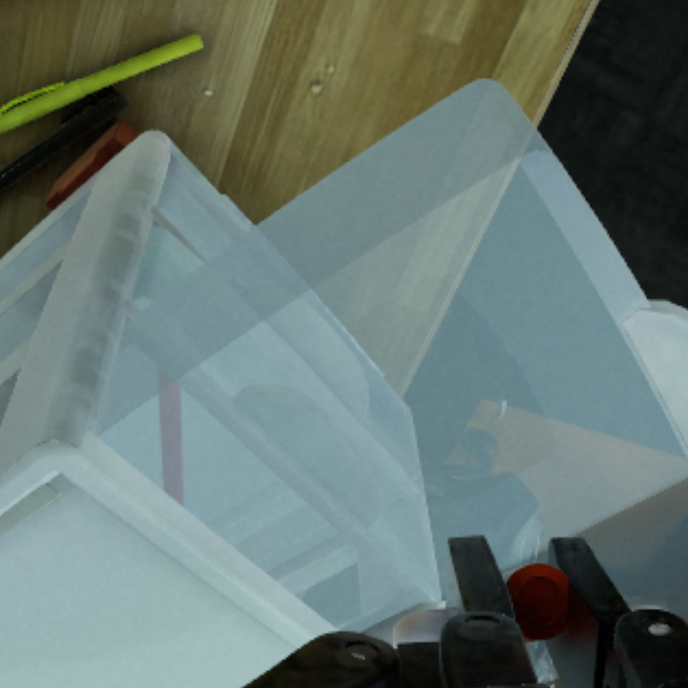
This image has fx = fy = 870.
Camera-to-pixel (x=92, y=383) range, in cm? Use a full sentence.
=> Pixel (x=92, y=383) is at a depth of 29.2 cm.
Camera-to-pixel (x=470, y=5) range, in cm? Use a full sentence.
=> Pixel (x=470, y=5) is at a depth of 48.6 cm.
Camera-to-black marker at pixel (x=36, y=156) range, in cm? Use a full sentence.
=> The black marker at pixel (x=36, y=156) is at a depth of 51.0 cm.
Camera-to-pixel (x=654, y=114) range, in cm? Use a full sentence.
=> Pixel (x=654, y=114) is at a depth of 132.2 cm.
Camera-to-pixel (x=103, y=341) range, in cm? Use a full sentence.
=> Pixel (x=103, y=341) is at a depth of 31.2 cm.
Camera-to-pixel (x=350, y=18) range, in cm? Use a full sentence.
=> Pixel (x=350, y=18) is at a depth of 48.8 cm.
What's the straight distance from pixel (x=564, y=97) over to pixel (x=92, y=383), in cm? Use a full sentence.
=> The vector from pixel (x=564, y=97) to pixel (x=92, y=383) has a length of 116.9 cm.
